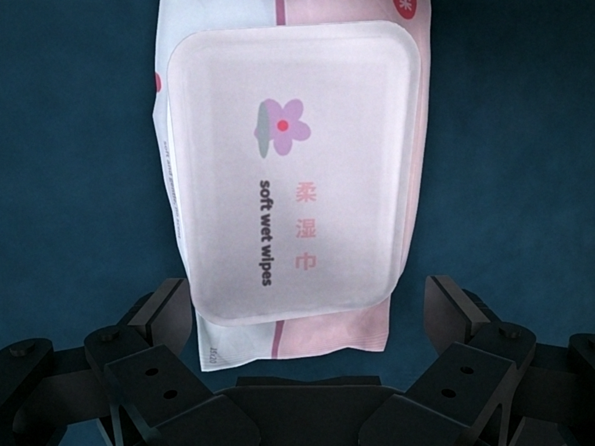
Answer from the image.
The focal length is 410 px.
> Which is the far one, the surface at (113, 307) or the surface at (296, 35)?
The surface at (113, 307).
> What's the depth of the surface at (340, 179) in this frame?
128 millimeters.
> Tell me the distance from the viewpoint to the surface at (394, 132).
126 millimeters.
